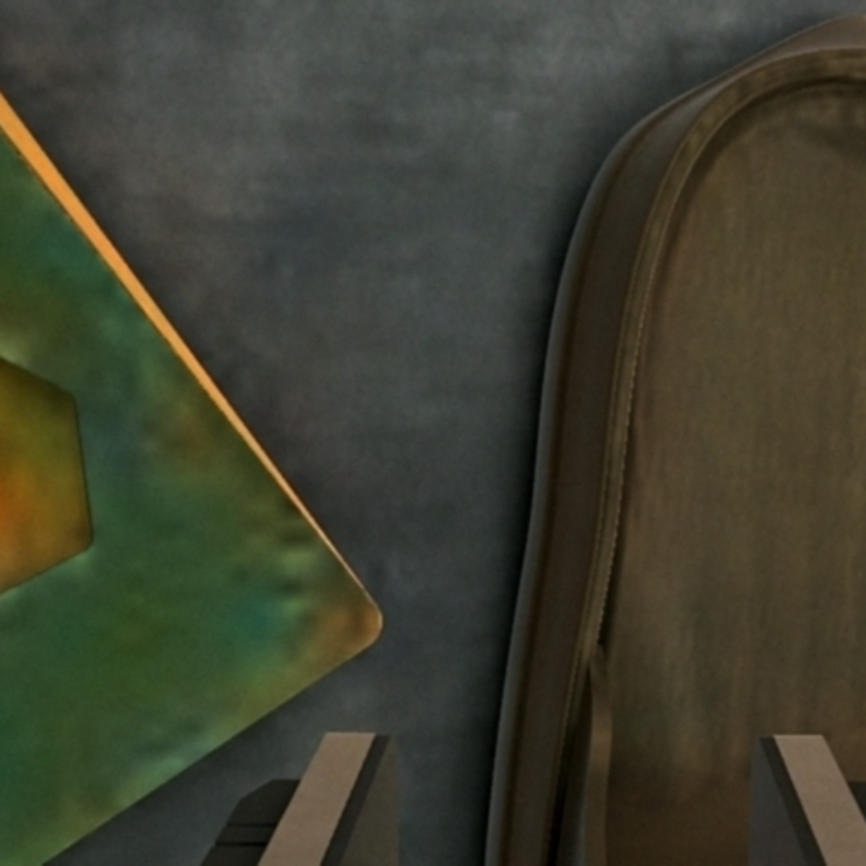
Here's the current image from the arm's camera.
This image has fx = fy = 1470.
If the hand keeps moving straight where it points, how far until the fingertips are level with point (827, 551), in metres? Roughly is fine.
Roughly 0.11 m
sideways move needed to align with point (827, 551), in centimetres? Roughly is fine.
4 cm to the right
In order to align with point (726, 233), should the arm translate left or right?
Right
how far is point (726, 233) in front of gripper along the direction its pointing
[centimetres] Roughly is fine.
Roughly 10 cm
